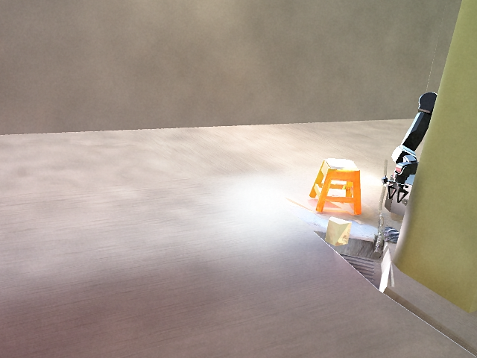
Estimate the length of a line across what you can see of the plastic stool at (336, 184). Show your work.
Real span ≈ 28.7 cm
Edge pixels: (335, 202), (338, 158)
Apparent span = √((338 − 335)² + (202 − 158)²) = 44 px
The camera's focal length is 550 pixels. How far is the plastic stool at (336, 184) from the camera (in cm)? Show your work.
Distance from the camera = focal length × real span / apparent span = 550 × 28.7 / 44 = 358.8 cm
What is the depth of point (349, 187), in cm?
358.9
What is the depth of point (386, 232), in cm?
316.4
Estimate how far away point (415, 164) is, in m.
2.975
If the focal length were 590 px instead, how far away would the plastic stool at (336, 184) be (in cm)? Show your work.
Distance from the camera = focal length × real span / apparent span = 590 × 28.7 / 44 = 384.8 cm
